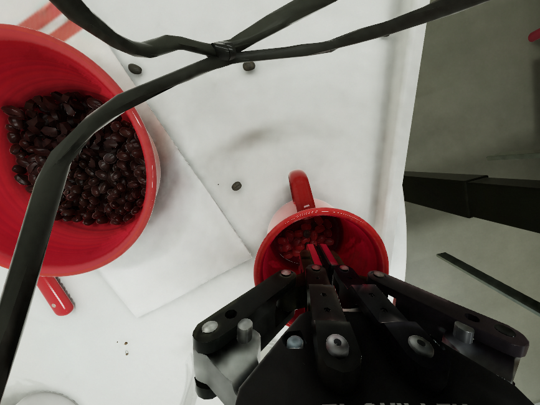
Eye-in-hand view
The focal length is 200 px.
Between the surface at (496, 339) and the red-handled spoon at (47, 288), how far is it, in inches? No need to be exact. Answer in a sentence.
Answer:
I'd say 14 in.
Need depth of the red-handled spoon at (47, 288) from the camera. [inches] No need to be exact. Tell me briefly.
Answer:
Roughly 9 in from the viewpoint.
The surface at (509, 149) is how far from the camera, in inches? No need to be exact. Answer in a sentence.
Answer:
It's roughly 33 in from the lens.
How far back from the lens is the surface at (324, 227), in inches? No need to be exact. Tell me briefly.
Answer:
Roughly 8 in from the viewpoint.
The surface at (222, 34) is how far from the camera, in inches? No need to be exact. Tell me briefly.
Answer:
Roughly 7 in.
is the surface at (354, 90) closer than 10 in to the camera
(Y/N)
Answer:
Y
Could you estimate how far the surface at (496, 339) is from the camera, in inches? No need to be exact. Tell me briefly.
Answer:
3 in or so.
